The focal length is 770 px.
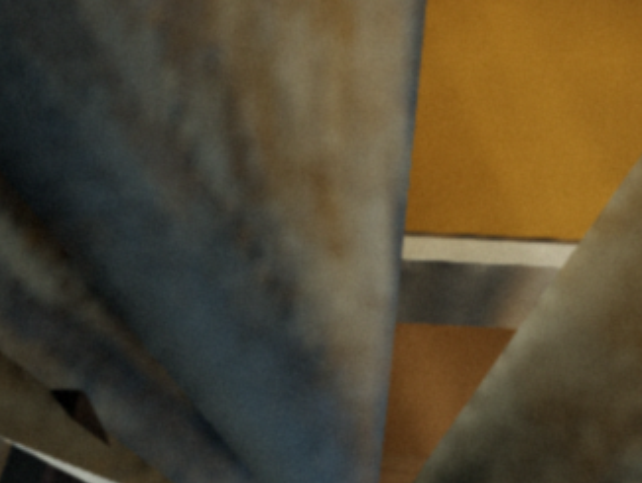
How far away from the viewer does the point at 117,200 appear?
0.347 ft

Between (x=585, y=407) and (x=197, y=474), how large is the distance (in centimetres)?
10.9

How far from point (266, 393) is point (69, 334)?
107mm

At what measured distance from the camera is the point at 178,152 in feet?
0.347

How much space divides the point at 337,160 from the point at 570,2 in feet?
1.795

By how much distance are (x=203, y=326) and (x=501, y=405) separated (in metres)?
0.130

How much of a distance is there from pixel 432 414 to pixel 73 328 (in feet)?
3.800

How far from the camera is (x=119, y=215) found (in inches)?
4.29

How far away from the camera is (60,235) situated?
107 millimetres

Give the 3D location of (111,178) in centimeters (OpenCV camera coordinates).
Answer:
(-2.7, -0.8, 10.2)

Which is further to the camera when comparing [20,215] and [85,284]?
[85,284]

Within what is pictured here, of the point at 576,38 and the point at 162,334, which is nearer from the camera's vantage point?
the point at 162,334

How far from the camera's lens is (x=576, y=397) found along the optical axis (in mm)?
141

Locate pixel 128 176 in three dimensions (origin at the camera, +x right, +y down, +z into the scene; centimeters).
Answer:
(-2.5, -0.8, 10.3)

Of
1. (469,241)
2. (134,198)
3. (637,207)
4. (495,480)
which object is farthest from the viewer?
(469,241)

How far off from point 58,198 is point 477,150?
501 millimetres

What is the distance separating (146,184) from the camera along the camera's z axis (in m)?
0.107

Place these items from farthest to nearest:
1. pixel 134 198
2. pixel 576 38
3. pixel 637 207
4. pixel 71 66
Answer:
pixel 576 38
pixel 637 207
pixel 134 198
pixel 71 66

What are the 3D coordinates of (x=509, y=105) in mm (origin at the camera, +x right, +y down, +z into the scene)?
(146, -105, 591)

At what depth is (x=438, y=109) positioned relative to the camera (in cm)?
59.2

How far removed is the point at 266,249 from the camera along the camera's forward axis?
14.8 cm

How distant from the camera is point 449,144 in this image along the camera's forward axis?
577mm

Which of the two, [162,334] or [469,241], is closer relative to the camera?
[162,334]
